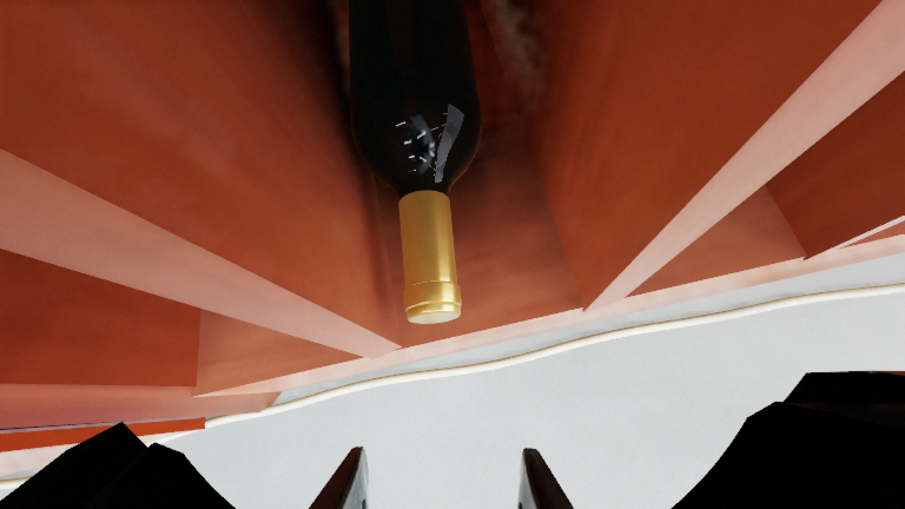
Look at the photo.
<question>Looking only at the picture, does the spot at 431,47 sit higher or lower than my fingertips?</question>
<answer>higher</answer>
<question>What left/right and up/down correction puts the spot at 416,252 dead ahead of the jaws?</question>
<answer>left 1.4 cm, then up 2.3 cm</answer>
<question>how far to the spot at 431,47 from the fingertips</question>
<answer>18.3 cm</answer>
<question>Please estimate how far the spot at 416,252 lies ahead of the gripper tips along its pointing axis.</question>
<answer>9.1 cm</answer>
